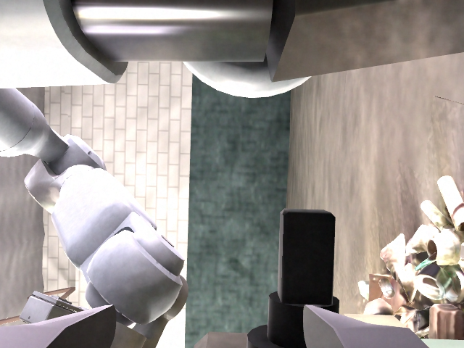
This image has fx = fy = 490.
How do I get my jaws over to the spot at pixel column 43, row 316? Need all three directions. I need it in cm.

In gripper coordinates, the offset from the fingertips to the spot at pixel column 43, row 316 is 15.2cm to the left, 10.5cm down and 29.0cm forward.

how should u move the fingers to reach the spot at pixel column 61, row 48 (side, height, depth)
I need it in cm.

Relative to the gripper's fingertips, the spot at pixel column 61, row 48 is positioned 7.5cm to the left, 8.4cm up and 12.4cm forward.

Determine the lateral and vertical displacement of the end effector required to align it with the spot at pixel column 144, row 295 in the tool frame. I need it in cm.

In the gripper's own frame, pointing the fingers straight at the spot at pixel column 144, row 295 calls for a shift of 7.8cm to the left and 10.5cm down.

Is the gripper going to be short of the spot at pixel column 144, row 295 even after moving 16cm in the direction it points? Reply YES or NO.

YES

